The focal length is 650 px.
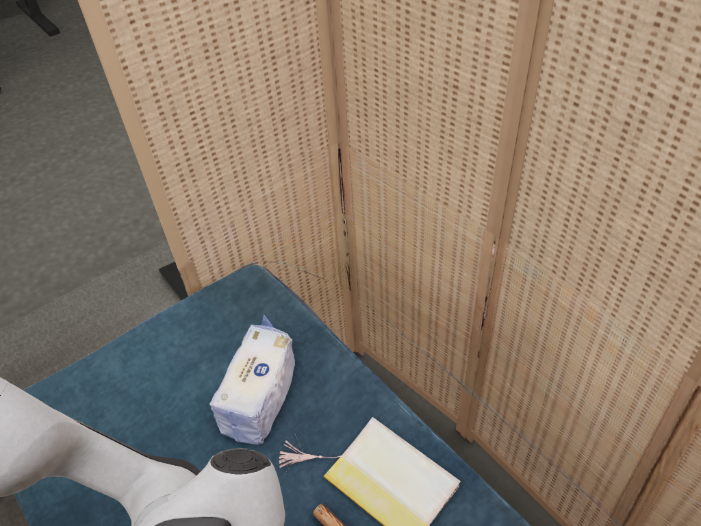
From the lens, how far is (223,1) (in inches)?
49.64

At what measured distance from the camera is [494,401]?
70.76 inches

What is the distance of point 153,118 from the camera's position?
1.30 metres

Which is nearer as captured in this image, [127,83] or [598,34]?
[598,34]

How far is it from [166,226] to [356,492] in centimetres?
71.3

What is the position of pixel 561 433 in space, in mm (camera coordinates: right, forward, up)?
(518, 1595, -419)

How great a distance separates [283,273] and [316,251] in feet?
0.39

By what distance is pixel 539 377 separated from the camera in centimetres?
155.7

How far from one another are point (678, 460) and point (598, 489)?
1.071ft

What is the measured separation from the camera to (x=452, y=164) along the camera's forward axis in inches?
55.50

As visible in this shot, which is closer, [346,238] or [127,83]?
[127,83]

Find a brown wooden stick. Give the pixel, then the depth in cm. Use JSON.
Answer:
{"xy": [324, 511], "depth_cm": 116.3}

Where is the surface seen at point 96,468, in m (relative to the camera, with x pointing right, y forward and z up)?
(-0.310, 0.791, -0.250)

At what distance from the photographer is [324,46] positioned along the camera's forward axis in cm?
147.5

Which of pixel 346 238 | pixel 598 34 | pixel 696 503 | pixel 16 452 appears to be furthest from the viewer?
pixel 346 238

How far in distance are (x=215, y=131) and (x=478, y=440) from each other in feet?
3.98

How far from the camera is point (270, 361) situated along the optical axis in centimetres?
131.1

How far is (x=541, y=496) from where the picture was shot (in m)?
1.83
